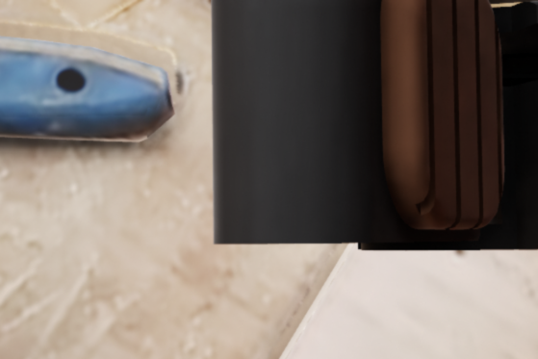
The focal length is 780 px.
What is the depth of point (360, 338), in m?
0.180
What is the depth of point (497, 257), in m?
0.199
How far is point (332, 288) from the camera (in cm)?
18.5
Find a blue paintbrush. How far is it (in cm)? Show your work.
Pixel: (2, 83)
Edge pixels: (18, 137), (21, 38)
Apparent size = sqrt((21 - 18)^2 + (137 - 38)^2) = 99 px
True size ≈ 2.6 cm
Distance = focal length * true size / apparent size = 780 * 2.6 / 99 = 20.5 cm
